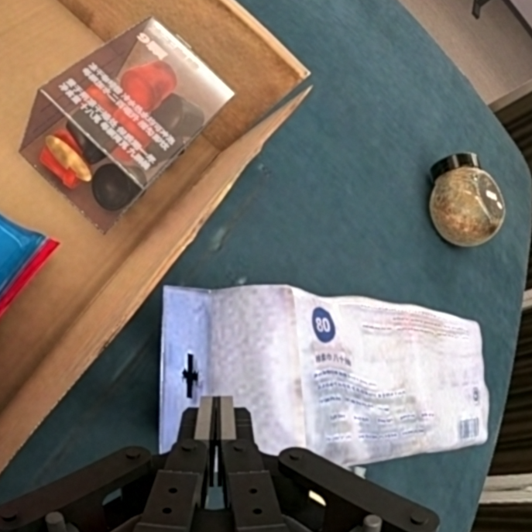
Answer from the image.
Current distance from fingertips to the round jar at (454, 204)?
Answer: approx. 41.1 centimeters
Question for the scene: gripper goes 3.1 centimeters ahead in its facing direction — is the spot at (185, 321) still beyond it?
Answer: yep
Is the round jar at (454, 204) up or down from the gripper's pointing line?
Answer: up
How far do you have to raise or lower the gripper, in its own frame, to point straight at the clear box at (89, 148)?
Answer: 11.5 centimeters up
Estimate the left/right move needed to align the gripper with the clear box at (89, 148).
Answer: 7.2 centimeters left
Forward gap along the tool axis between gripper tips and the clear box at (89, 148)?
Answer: approx. 8.5 centimeters
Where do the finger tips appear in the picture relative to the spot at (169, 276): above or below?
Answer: below
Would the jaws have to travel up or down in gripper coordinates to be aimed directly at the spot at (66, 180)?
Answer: up
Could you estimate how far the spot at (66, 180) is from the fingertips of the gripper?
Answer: approx. 18.0 centimeters
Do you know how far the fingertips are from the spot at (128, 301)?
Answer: approx. 6.6 centimeters
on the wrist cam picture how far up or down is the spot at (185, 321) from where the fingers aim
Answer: 2.1 centimeters up
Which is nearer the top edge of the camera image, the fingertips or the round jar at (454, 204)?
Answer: the round jar at (454, 204)
